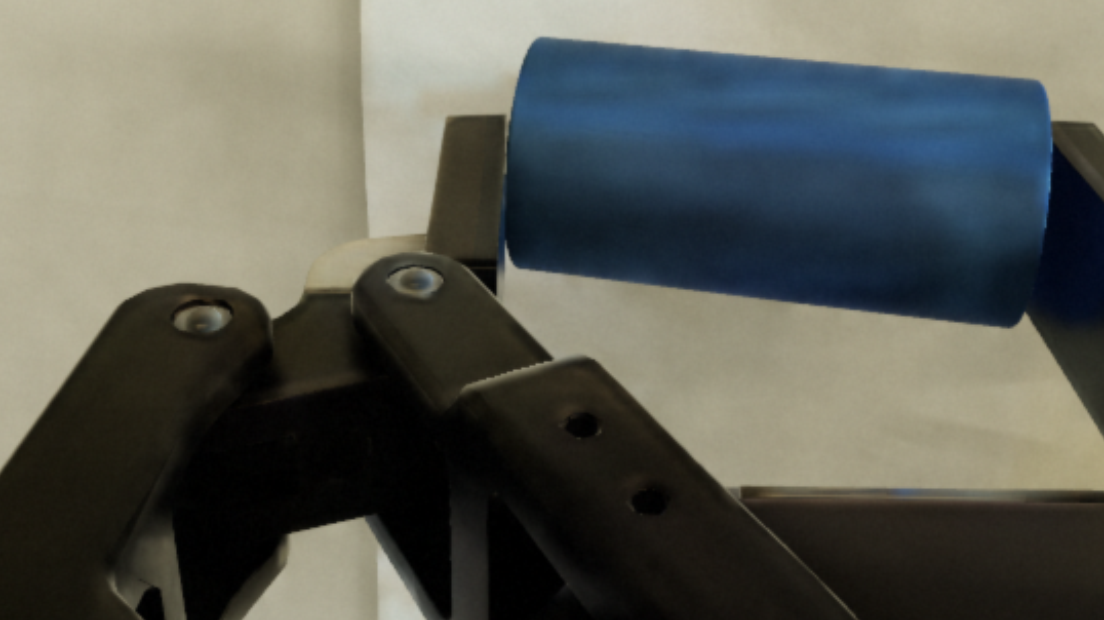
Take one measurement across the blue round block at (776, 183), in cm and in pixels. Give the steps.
Real size ≈ 2.8 cm
Opposite edges: (766, 299), (787, 57)
Size in pixels = √((787 − 766)² + (299 − 57)²) = 243 px
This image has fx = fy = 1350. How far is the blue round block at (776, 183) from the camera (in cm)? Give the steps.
Depth = focal length × real size ÷ size in pixels = 1350 × 2.8 ÷ 243 = 15.6 cm
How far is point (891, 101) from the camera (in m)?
0.149
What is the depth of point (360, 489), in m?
0.122
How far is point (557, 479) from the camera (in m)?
0.091
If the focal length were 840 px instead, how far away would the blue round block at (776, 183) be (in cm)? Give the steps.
Depth = focal length × real size ÷ size in pixels = 840 × 2.8 ÷ 243 = 9.7 cm
